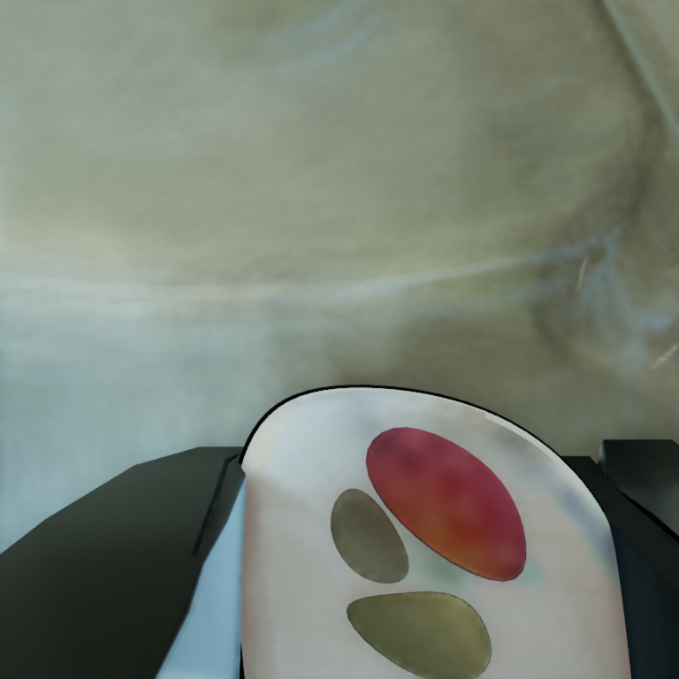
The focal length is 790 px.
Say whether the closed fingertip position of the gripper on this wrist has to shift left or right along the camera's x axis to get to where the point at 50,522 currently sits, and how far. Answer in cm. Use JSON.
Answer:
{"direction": "left", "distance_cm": 2.7}

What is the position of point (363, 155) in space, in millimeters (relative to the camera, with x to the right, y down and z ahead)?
(3, -23, 98)

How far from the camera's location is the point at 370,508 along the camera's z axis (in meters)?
0.063

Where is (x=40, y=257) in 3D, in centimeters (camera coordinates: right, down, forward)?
(-4.1, -1.1, 10.8)

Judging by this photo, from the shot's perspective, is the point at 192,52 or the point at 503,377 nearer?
the point at 192,52

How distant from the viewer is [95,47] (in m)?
0.078

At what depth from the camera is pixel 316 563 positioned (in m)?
0.062

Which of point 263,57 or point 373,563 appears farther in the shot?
point 263,57

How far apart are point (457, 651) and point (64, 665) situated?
0.030 meters

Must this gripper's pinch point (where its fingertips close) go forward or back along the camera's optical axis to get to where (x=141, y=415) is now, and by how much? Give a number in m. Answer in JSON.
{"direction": "forward", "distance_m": 0.033}

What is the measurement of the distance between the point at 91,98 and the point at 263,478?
4.6cm

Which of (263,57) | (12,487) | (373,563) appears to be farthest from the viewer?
(12,487)

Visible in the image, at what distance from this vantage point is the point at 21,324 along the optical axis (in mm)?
111

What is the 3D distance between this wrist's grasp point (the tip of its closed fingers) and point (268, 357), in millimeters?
48

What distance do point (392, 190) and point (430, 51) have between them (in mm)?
24

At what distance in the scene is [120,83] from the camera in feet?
0.270

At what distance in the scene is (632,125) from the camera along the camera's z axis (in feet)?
0.323

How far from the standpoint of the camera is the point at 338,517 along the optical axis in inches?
2.47

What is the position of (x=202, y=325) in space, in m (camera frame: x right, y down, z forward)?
(-0.021, -0.002, 0.120)

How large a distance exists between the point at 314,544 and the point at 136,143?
0.053 meters

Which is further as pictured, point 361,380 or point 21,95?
point 361,380

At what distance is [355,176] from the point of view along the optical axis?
0.102 m

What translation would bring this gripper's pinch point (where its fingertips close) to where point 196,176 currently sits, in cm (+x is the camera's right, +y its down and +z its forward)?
(-2.4, -4.3, 1.7)

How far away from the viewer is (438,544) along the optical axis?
0.061 m

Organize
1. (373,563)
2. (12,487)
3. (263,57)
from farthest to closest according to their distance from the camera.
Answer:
(12,487), (263,57), (373,563)
